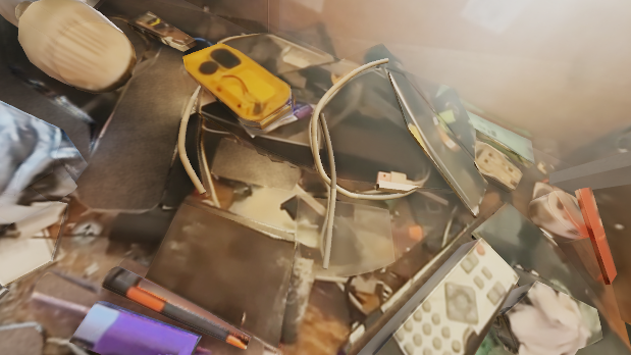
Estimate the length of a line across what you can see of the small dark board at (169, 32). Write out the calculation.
True size ~ 8.4 cm
Edges: (134, 17), (197, 44)
Size in the image = sqrt((197 - 134)**2 + (44 - 17)**2) = 69 px
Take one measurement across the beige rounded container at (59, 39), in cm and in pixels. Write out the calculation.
True size ~ 6.8 cm
Edges: (48, 75), (96, 11)
Size in the image = sqrt((96 - 48)**2 + (75 - 11)**2) = 80 px
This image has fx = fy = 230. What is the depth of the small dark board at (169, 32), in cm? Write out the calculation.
Depth = focal length * true size / size in the image = 230 * 8.4 / 69 = 28.0 cm
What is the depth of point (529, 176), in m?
0.286
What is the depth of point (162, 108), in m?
0.234
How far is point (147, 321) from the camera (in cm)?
14.0
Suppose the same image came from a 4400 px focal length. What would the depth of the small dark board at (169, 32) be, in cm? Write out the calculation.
Depth = focal length * true size / size in the image = 4400 * 8.4 / 69 = 535.7 cm
